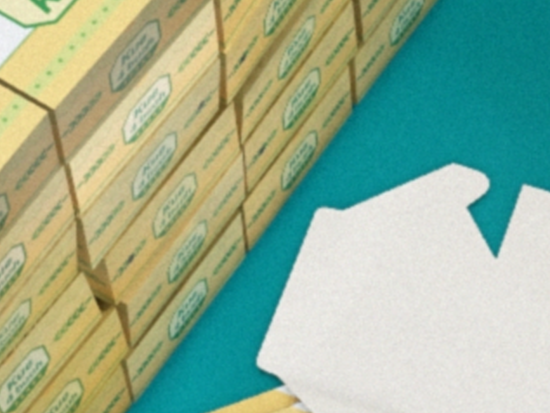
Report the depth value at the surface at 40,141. ~158 cm
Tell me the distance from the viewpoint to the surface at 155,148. ~173 cm
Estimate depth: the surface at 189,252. ~187 cm
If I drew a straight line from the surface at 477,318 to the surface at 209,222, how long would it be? ~21 cm
